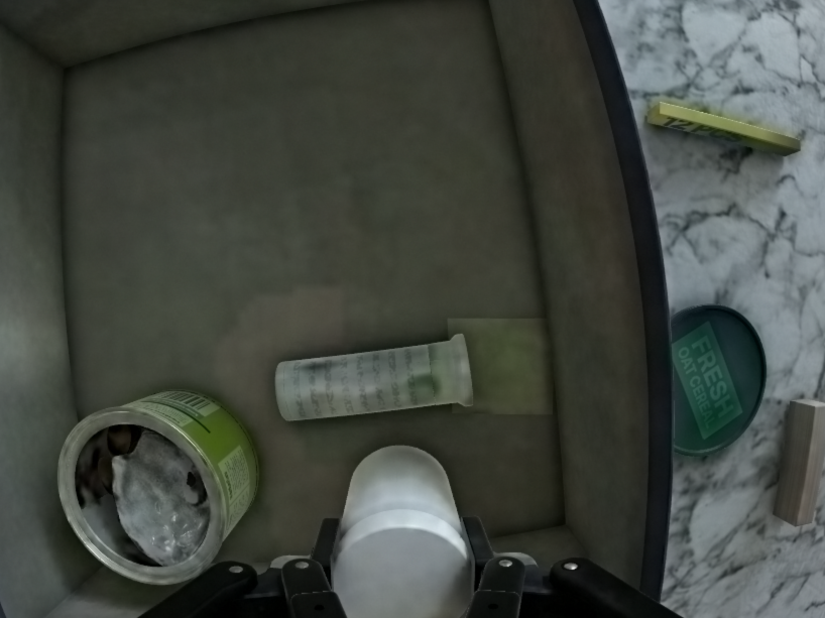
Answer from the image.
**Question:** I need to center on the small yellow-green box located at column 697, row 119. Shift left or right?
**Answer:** Right.

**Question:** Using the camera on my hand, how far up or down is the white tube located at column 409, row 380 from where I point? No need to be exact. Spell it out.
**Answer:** Five centimetres up.

